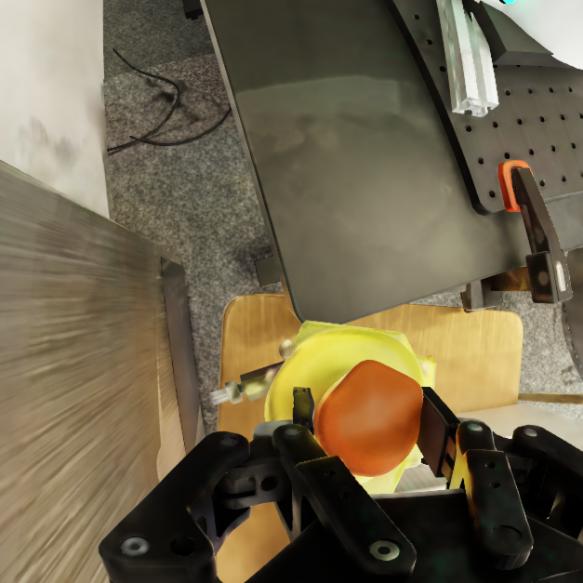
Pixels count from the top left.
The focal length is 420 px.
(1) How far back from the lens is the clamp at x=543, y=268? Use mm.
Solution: 246 mm
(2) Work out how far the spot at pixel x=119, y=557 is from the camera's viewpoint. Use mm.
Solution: 62 mm
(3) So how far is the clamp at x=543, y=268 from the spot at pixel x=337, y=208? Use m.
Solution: 0.147 m
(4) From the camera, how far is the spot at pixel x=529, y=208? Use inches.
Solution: 10.1 in
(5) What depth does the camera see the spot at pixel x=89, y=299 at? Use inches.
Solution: 16.7 in
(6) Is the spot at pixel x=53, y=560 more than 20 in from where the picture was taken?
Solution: Nope
